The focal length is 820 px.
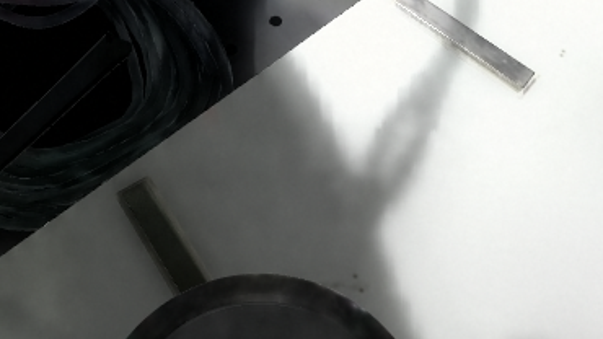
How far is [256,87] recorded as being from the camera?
0.299 meters

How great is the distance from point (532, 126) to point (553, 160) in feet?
0.048

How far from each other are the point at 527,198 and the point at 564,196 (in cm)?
1.3

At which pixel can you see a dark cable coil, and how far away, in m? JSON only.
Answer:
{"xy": [171, 26], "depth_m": 0.344}

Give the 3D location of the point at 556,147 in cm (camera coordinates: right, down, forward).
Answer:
(9.1, -0.8, 29.9)

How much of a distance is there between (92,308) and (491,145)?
0.149 meters

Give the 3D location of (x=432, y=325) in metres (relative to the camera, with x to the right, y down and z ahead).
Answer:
(0.042, 0.050, 0.271)

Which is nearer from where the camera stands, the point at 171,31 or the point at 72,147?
the point at 72,147

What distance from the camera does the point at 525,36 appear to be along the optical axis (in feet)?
1.038

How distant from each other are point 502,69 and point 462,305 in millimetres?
90

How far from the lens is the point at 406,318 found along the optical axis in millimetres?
271

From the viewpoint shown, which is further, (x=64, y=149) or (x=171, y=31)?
(x=171, y=31)

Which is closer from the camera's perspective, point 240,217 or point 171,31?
point 240,217

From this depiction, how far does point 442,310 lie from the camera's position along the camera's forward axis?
273 millimetres

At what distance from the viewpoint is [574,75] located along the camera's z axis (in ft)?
1.021

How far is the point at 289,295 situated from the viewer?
0.141 meters

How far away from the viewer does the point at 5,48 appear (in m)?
0.359

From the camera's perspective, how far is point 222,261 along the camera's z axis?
27.3 centimetres
